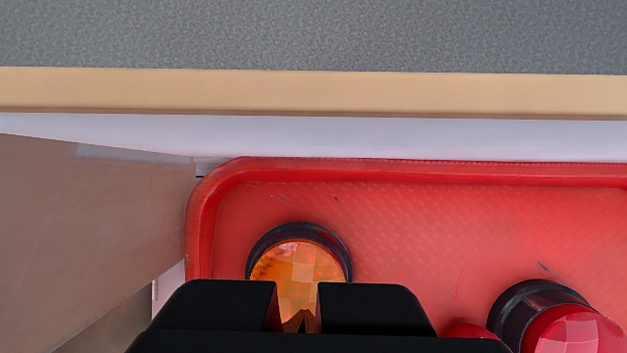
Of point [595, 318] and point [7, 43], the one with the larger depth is point [7, 43].
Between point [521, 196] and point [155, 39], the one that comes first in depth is point [521, 196].
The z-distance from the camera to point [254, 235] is 182 mm.
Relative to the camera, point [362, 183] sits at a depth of 181 mm.
